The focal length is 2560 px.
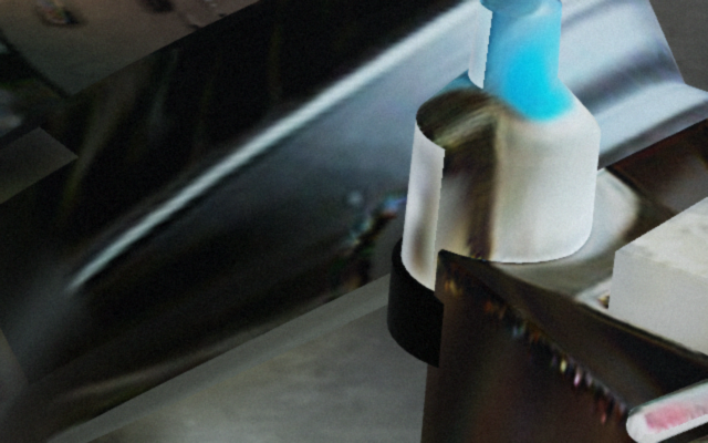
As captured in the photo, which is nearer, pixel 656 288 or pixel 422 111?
pixel 656 288

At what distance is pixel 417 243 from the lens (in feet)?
2.281

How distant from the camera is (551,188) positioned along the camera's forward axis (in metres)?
0.676

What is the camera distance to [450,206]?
68.1cm

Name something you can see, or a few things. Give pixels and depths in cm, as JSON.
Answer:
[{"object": "round-ended rod", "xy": [674, 413], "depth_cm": 55.5}, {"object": "small bottle", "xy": [530, 185], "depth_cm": 67.3}]

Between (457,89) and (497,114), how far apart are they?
1.6 cm

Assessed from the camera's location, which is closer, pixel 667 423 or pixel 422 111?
pixel 667 423

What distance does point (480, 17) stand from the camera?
673 millimetres

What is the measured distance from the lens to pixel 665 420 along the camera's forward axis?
554 mm

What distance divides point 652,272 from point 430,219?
7.0 centimetres

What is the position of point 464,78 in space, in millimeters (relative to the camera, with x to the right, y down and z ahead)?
(29, -38, 686)

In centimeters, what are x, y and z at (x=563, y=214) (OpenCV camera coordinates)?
(5.6, -0.2, 68.2)

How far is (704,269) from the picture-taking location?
0.641 meters

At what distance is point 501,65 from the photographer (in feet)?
2.206

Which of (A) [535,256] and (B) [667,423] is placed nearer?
(B) [667,423]

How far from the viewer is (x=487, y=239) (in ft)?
2.233

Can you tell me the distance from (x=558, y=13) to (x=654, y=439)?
6.14 inches

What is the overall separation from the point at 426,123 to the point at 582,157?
4.3 cm
